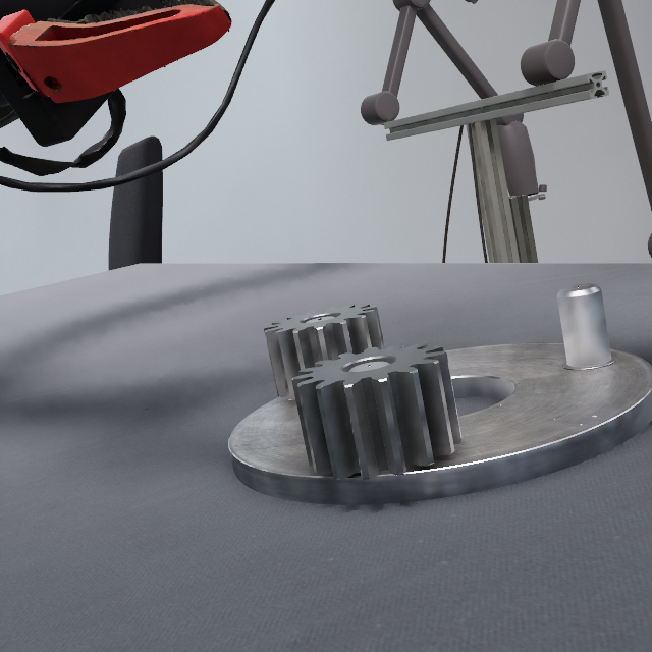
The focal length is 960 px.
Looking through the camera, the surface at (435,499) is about 9.8 inches away.
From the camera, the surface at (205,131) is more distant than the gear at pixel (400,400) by 16.6 inches.
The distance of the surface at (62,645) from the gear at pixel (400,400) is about 3.9 inches.
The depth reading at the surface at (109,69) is 11.0 inches.
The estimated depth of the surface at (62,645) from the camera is 8.2 inches.
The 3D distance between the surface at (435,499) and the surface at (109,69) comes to 6.0 inches.
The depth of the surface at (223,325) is 24.1 inches.
